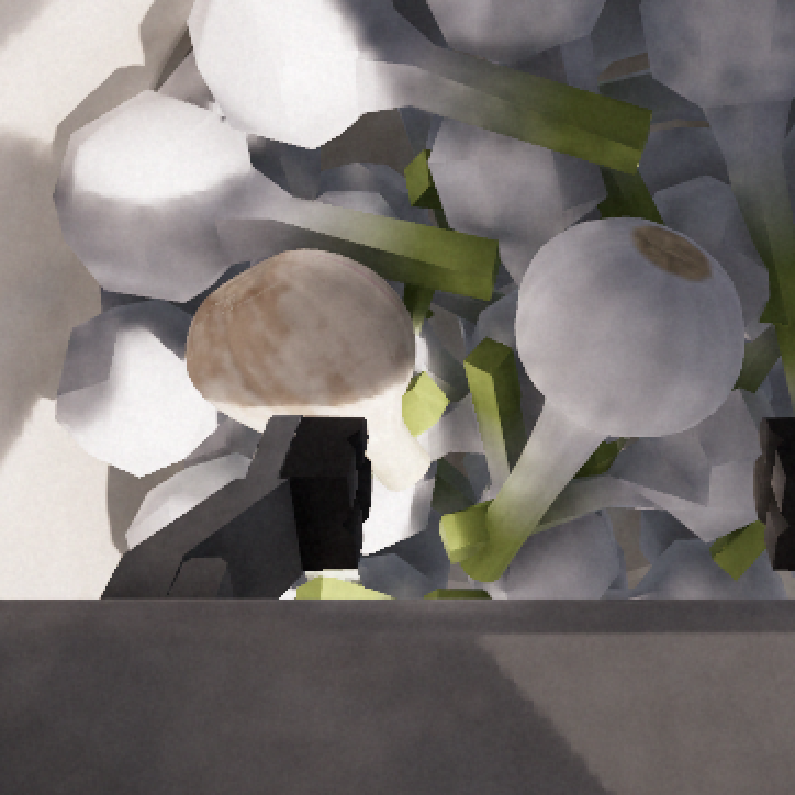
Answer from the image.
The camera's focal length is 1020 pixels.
Query: The white garlic bulb at x=596, y=304 closer than 5cm to the fingertips?
Result: yes
Query: The spot at x=611, y=499 closer than 4cm to the fingertips?
Result: no
Query: The spot at x=728, y=482 closer than 20cm to the fingertips?
Result: yes
